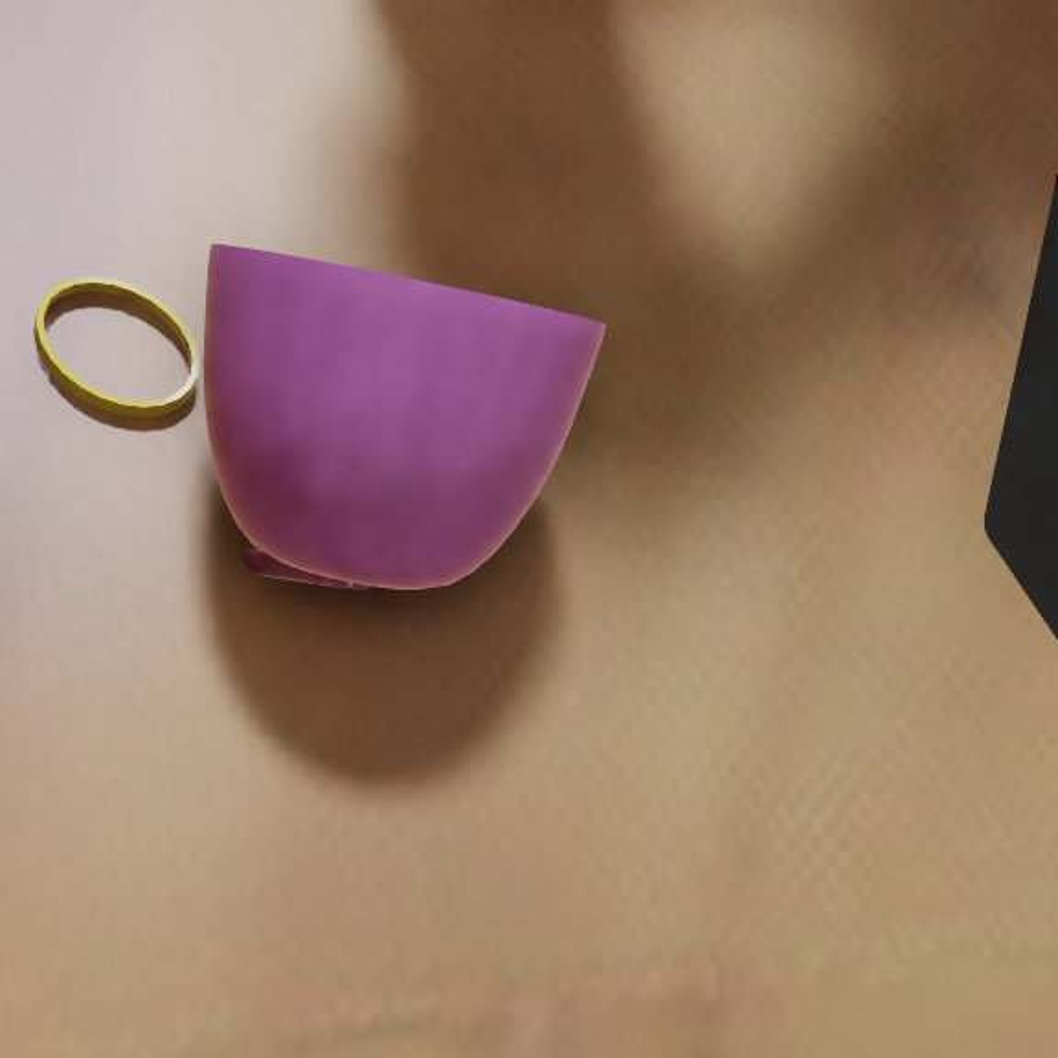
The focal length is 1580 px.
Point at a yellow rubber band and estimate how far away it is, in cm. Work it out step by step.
Location: (107, 403)
Edges: (38, 308), (194, 386)
Size in pixels = sqrt((194 - 38)^2 + (386 - 308)^2) = 174 px
True size ≈ 1.8 cm
Depth = focal length * true size / size in pixels = 1580 * 1.8 / 174 = 16.3 cm
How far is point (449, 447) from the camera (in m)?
0.133
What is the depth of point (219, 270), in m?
0.139
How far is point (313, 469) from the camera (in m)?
0.135
